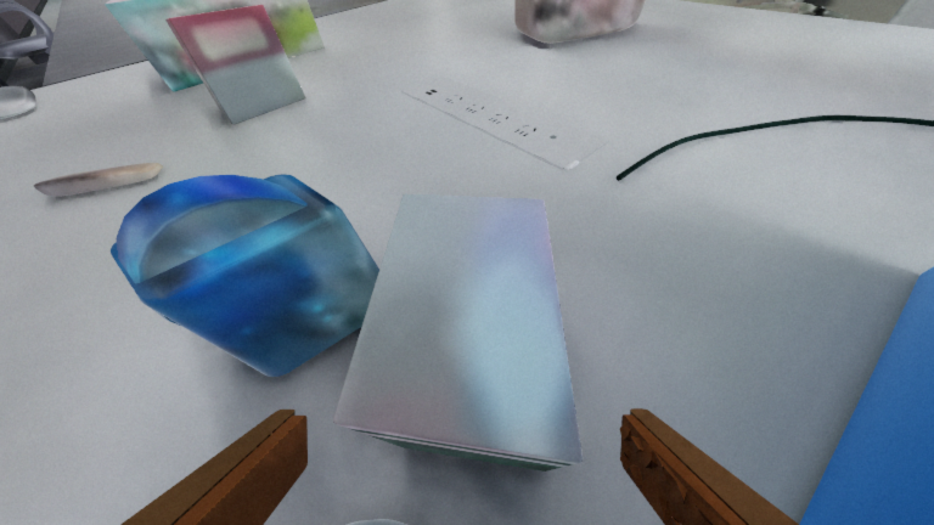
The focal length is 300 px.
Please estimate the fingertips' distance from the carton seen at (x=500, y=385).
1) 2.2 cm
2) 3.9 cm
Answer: 1
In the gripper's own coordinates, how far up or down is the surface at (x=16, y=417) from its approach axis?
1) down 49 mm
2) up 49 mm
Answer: 1
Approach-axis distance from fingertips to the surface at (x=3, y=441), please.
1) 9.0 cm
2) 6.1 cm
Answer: 1
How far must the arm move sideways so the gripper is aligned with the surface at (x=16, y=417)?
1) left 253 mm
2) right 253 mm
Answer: 1
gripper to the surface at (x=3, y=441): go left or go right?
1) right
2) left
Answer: 2
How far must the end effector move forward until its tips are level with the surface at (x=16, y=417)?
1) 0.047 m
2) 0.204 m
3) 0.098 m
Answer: 3
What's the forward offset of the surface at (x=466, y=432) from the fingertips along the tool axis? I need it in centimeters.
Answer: 1.2 cm
